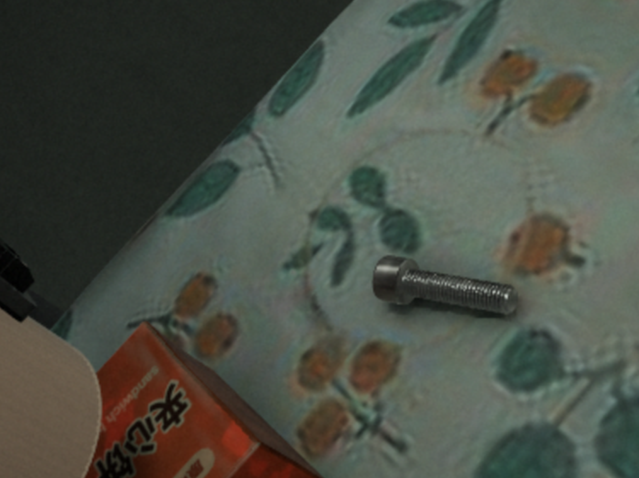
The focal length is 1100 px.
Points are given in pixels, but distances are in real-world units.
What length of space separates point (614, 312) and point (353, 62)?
183mm

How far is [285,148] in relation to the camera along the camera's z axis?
1.577 ft

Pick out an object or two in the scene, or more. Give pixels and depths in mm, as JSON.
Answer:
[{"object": "small silver bolt", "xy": [399, 283], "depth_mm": 389}]

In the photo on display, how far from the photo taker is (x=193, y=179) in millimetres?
508

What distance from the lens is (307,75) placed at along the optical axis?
1.634 ft

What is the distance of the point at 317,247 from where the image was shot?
439 mm

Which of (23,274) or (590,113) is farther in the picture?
(590,113)

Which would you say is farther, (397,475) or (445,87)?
(445,87)

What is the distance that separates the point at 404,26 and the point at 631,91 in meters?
0.118

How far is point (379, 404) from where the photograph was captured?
0.384 meters

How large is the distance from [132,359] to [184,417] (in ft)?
0.135

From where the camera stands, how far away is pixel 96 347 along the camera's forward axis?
1.587ft

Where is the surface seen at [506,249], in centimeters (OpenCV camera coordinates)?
(6.5, 0.4, 38.8)

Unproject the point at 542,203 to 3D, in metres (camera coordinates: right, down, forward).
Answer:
(0.077, -0.012, 0.390)

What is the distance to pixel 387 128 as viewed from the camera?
0.452m

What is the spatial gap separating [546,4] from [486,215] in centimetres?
9.6

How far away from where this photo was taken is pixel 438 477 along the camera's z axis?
0.357 m

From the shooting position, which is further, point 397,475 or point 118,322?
point 118,322
